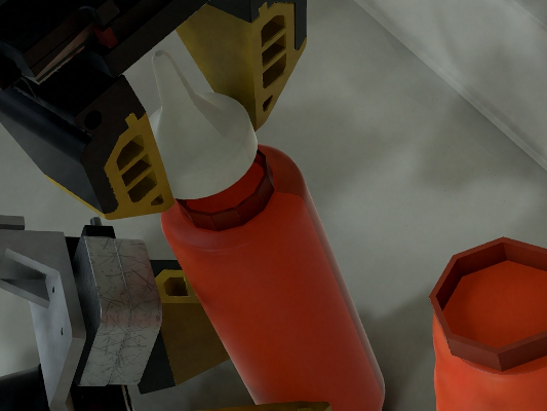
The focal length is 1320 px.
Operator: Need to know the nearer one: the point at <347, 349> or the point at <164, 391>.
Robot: point at <347, 349>
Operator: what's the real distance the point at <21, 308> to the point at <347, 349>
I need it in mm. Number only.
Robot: 211
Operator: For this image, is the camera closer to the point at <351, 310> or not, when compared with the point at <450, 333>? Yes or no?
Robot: no
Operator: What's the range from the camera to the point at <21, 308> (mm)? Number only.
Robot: 656
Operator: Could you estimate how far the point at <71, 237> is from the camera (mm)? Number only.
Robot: 489
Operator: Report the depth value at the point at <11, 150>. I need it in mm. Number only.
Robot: 735
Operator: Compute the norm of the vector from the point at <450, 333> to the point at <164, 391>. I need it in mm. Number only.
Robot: 332
